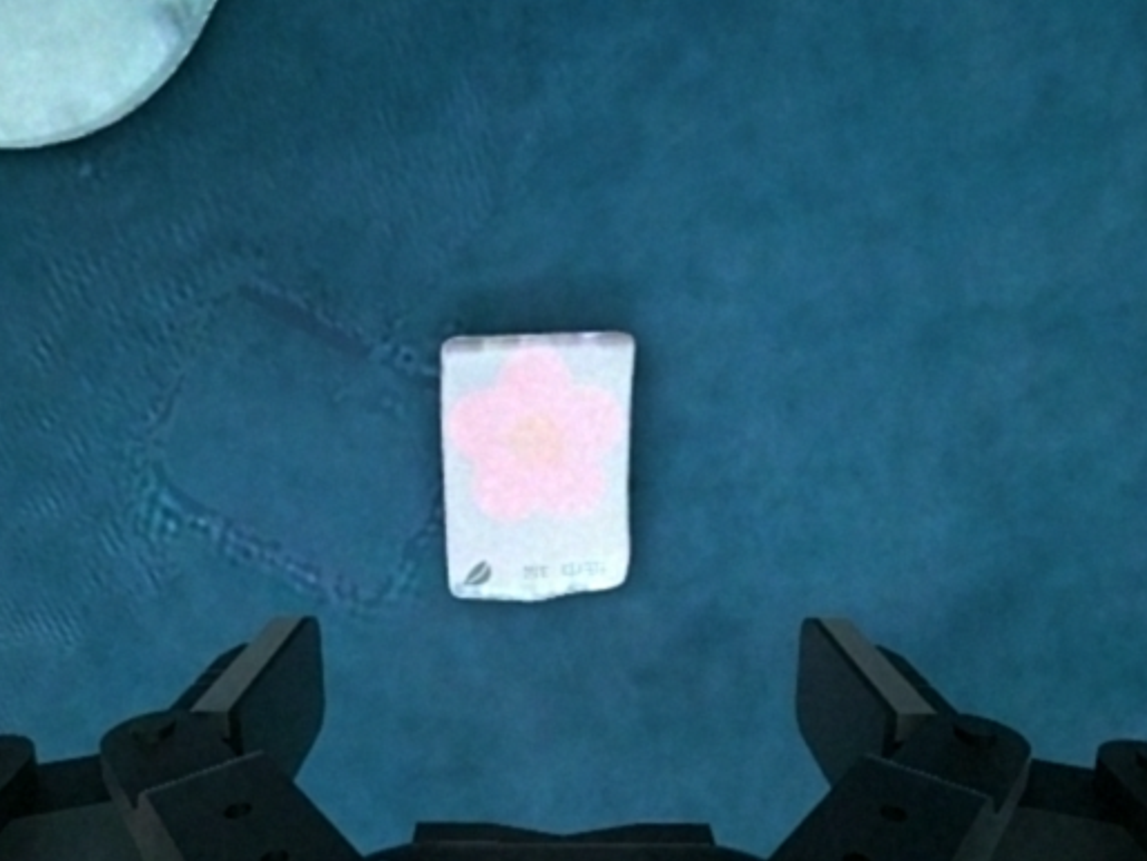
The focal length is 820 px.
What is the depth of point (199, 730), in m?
0.101
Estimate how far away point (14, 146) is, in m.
0.238
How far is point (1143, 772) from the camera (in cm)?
9.2
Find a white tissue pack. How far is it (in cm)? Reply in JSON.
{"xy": [527, 496], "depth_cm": 24.2}
